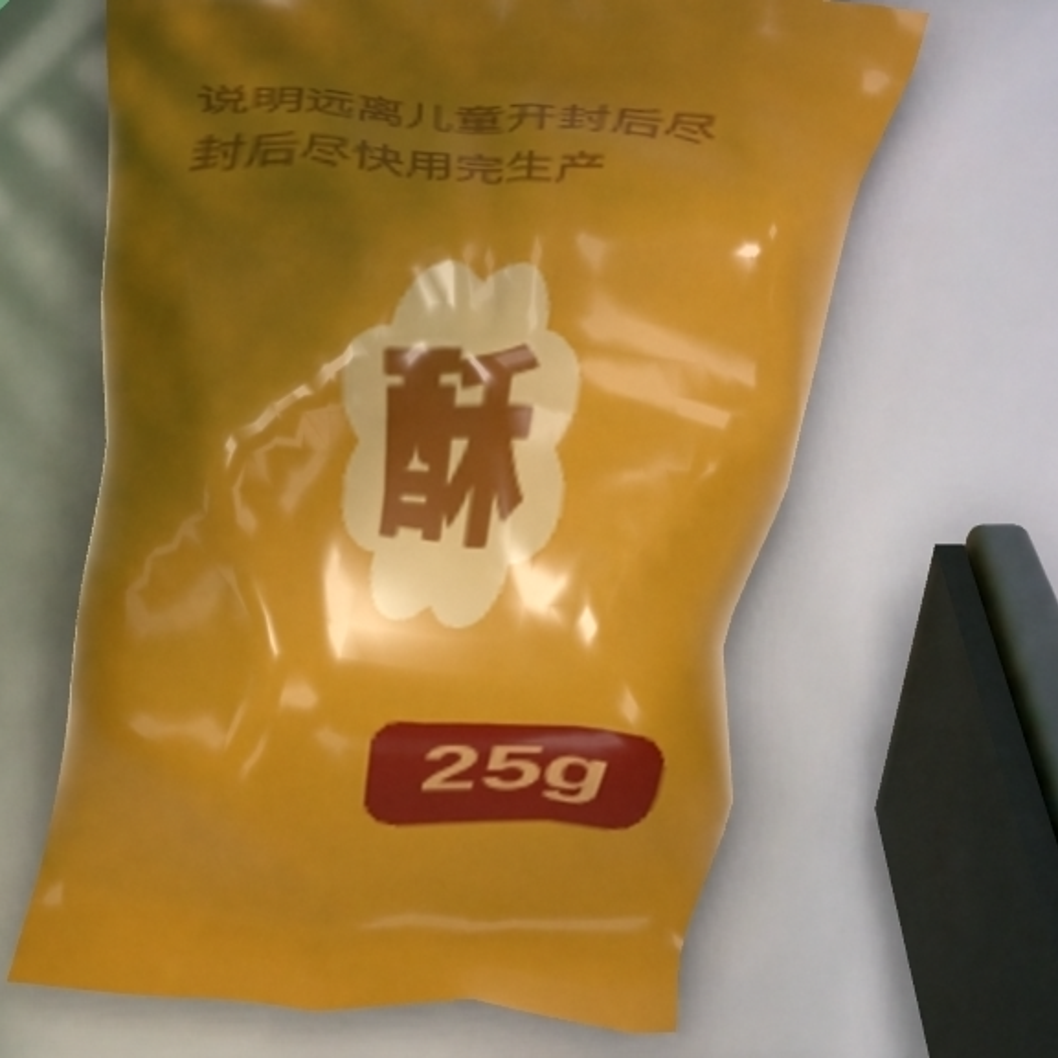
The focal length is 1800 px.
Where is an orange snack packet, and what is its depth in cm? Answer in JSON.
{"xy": [474, 779], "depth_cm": 13.5}
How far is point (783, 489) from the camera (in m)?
0.144
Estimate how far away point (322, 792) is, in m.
0.137
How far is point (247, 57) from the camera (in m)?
0.147
